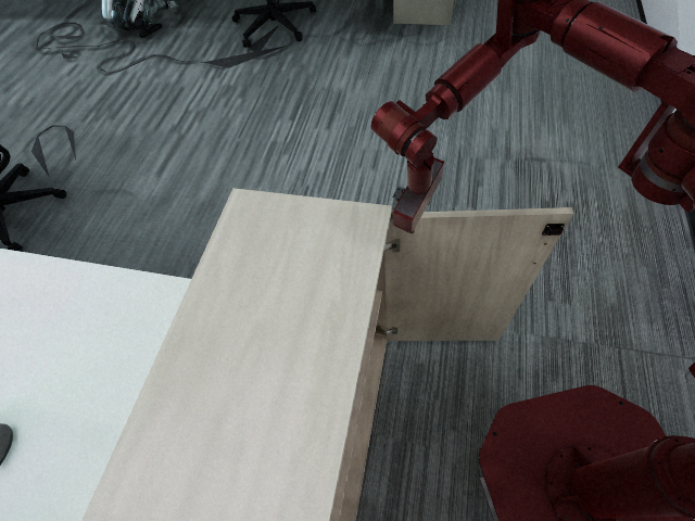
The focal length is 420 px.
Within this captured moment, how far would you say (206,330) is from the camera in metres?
0.883

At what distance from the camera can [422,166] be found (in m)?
0.727

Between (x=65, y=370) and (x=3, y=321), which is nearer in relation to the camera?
(x=65, y=370)

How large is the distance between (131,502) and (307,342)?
402 millimetres

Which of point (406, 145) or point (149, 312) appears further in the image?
point (149, 312)

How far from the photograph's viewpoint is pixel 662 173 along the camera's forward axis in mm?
592

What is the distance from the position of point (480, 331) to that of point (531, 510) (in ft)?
1.947

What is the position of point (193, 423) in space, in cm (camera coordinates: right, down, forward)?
(-28.5, 30.3, 78.4)

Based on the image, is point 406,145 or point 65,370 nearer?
point 406,145

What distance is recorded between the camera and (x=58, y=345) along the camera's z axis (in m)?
1.064

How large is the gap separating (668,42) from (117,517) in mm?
1093

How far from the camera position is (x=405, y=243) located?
110.9 cm

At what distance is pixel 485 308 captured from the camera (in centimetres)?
142.6

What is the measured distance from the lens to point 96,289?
1.144 metres

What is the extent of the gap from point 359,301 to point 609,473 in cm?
72.7

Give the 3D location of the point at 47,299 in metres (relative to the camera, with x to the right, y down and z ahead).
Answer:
(-0.812, 0.104, 1.142)

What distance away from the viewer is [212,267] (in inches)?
38.05

